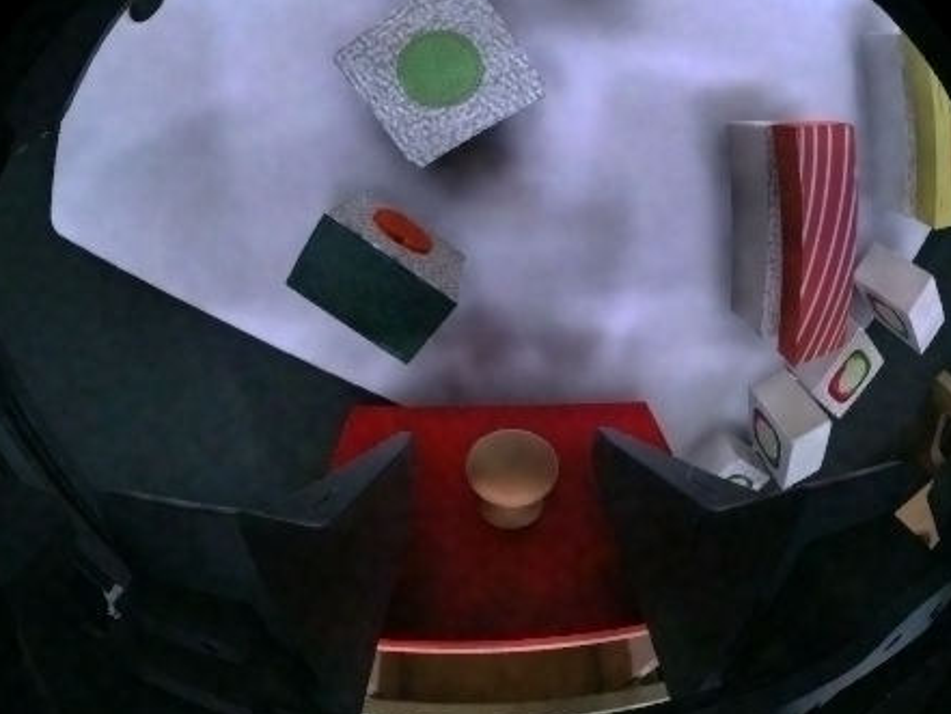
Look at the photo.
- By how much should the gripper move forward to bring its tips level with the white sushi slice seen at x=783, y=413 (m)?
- Around 0.019 metres to go.
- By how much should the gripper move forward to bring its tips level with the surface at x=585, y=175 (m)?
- Around 0.022 metres to go.
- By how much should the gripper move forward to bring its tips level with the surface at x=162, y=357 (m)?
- Around 0.044 metres to go.
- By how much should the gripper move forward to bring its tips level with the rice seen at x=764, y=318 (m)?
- Around 0.010 metres to go.
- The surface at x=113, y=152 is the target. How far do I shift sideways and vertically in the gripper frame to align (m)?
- Move the gripper 0.142 metres to the left and 0.105 metres up.
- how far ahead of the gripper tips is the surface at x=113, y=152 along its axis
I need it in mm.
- 13 millimetres ahead.
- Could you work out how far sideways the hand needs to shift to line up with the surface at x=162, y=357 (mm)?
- Close to 154 millimetres to the left.
